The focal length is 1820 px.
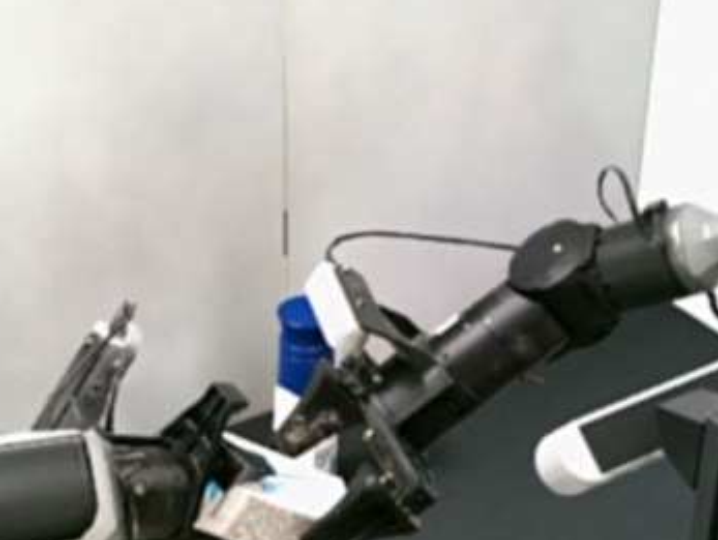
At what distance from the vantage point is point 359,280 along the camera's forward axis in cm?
119.8

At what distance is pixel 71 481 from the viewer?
2.488ft

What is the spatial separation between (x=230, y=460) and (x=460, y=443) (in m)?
0.483

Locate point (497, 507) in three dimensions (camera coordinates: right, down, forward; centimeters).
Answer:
(11.4, 19.6, 150.7)

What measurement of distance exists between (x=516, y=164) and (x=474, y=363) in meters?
0.539

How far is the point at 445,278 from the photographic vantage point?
5.536 feet

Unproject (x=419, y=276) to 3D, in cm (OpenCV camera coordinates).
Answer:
(5.4, 0.6, 166.6)

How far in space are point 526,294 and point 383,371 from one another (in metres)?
0.106

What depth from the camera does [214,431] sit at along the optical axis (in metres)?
1.119

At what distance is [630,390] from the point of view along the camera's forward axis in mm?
1661

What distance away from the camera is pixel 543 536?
58.12 inches

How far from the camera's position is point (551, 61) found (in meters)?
1.643

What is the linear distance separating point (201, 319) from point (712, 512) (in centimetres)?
78.9

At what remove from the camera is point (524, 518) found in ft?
4.909

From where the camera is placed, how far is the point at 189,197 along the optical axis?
4.830 ft

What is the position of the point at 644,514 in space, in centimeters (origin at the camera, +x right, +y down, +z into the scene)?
(23.2, 19.9, 150.6)

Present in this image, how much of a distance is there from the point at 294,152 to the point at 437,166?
0.160m
